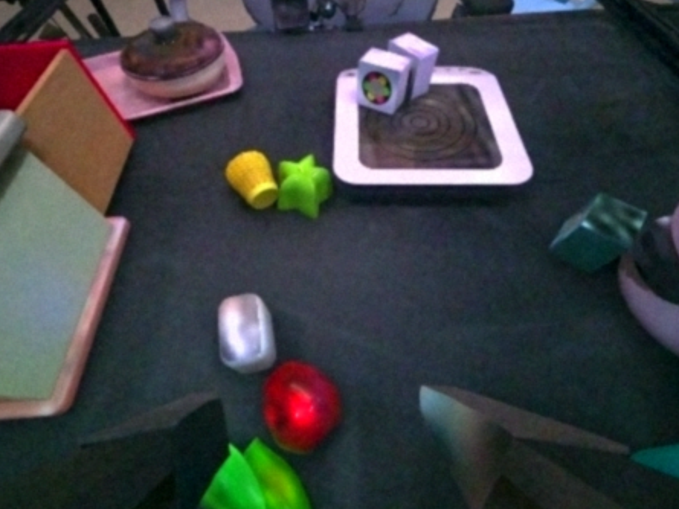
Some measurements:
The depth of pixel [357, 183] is 22.6 cm.
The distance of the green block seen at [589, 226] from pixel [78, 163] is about 37.0 cm.
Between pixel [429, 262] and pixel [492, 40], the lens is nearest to pixel [429, 262].
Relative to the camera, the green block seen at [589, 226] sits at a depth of 20.2 cm.
